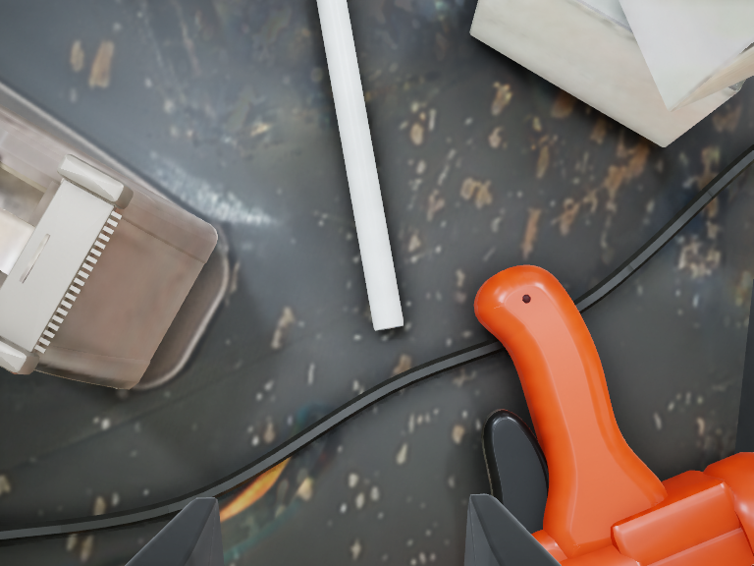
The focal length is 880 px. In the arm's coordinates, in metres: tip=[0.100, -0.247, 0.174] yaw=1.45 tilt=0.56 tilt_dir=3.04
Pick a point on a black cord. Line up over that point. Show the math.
Black cord: at (392, 384)
Going straight down, the gripper lands at: (358, 429)
Offset right in the picture ~ 0.012 m
Offset up in the picture ~ 0.016 m
Picture right, in the arm's axes = (cos(yaw), sin(yaw)) = (cos(1.45), sin(1.45)) = (0.121, 0.993)
Picture up, in the arm's axes = (-sin(yaw), cos(yaw)) = (-0.993, 0.121)
Move = offset right * picture right + offset up * picture up = 0.012 * (0.121, 0.993) + 0.016 * (-0.993, 0.121) = (-0.014, 0.014) m
New position = tip + move = (0.100, -0.247) + (-0.014, 0.014) = (0.086, -0.233) m
Distance to move = sqrt((-0.014)**2 + 0.014**2) = 0.01980 m
Lined up already (within 0.02 m)? 0.01980 < 0.02, so yes
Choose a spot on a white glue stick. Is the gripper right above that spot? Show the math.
White glue stick: at (356, 120)
Going straight down, the gripper lands at: (358, 429)
Offset right in the picture ~ 0.000 m
Offset up in the picture ~ 0.106 m
Picture right, in the arm's axes = (cos(yaw), sin(yaw)) = (cos(1.45), sin(1.45)) = (0.121, 0.993)
Picture up, in the arm's axes = (-sin(yaw), cos(yaw)) = (-0.993, 0.121)
Move = offset right * picture right + offset up * picture up = 0.000 * (0.121, 0.993) + 0.106 * (-0.993, 0.121) = (-0.105, 0.013) m
New position = tip + move = (0.100, -0.247) + (-0.105, 0.013) = (-0.005, -0.234) m
Distance to move = sqrt((-0.105)**2 + 0.013**2) = 0.106 m
Lined up (within 0.02 m)? 0.106 >= 0.02, so no
